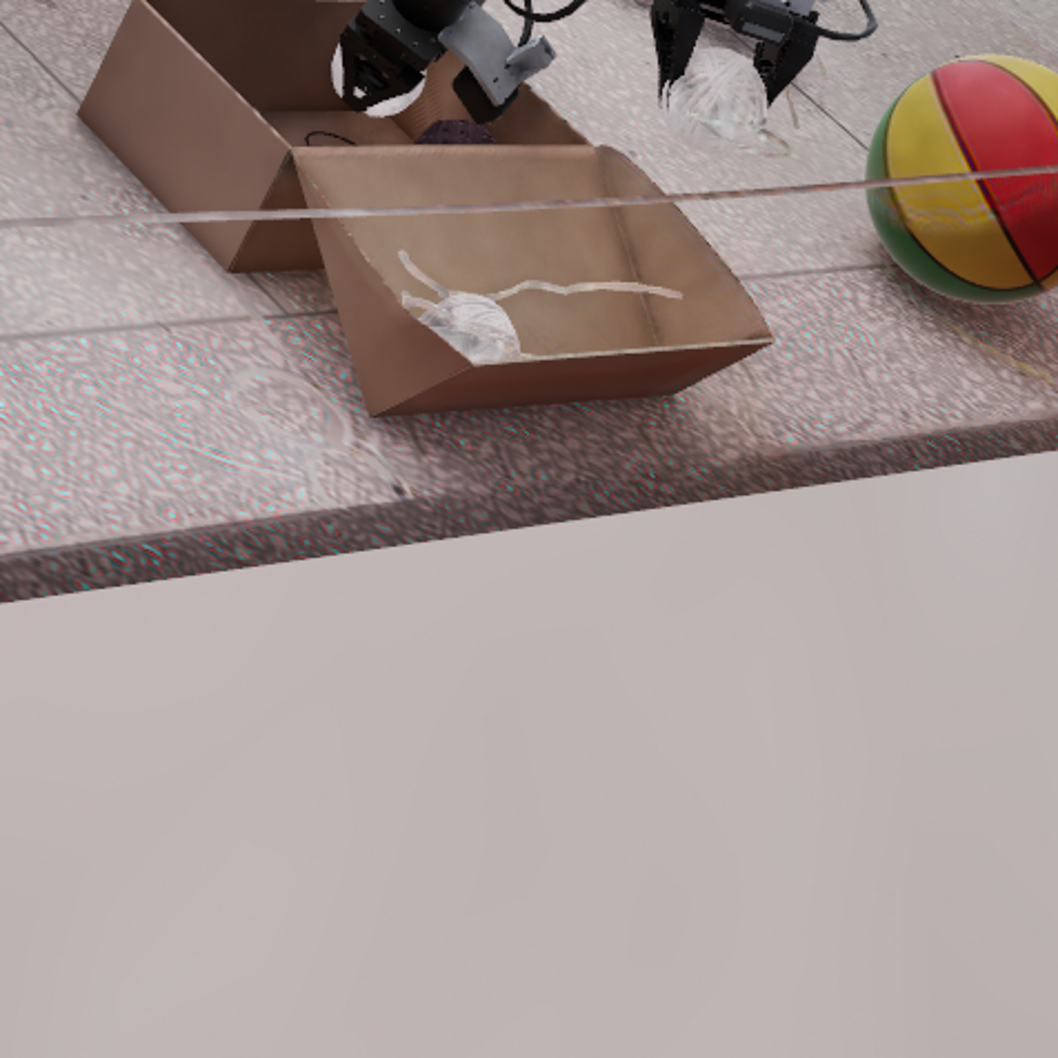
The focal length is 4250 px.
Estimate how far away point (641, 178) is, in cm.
315.8
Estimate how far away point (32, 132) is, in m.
3.036
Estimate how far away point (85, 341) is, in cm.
281.7
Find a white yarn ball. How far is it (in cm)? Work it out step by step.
Pixel: (721, 76)
Opposite edges: (673, 134), (766, 93)
Size in pixels = sqrt((766 - 673)^2 + (134 - 93)^2) = 102 px
Real size: about 7.3 cm
Depth = focal length * real size / size in pixels = 4250 * 7.3 / 102 = 304.2 cm
